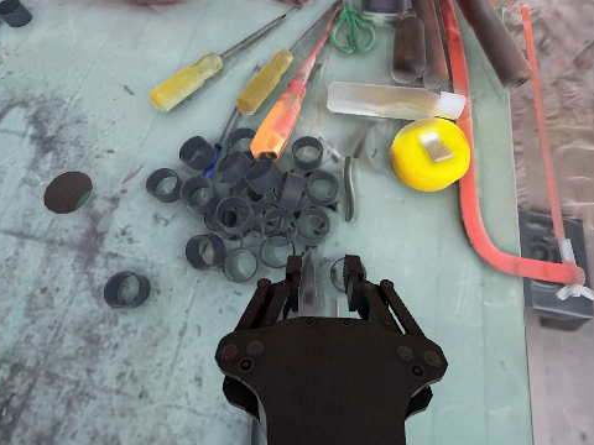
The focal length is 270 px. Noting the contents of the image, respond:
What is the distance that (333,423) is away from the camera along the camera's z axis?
0.284 ft

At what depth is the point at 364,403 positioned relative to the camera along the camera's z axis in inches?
3.60

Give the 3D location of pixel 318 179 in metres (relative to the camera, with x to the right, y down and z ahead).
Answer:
(0.022, -0.041, 0.265)

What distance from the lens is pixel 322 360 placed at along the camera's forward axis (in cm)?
10.5

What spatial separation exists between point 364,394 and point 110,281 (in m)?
0.220

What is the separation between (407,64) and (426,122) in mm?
75

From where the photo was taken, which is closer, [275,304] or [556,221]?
[275,304]

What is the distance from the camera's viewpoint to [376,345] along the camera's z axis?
11.0 cm

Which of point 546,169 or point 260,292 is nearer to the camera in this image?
point 260,292

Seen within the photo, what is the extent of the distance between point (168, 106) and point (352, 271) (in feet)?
0.833

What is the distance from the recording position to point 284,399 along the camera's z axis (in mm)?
93

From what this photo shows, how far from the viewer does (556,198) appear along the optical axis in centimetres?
24.5

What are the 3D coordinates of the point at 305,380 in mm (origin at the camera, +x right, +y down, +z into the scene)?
(3, 57, 98)

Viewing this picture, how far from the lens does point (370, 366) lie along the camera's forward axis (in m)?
0.103

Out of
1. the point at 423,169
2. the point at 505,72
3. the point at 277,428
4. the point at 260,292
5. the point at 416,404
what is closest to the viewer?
the point at 277,428

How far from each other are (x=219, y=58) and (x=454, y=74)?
0.254m

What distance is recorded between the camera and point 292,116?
0.837 feet

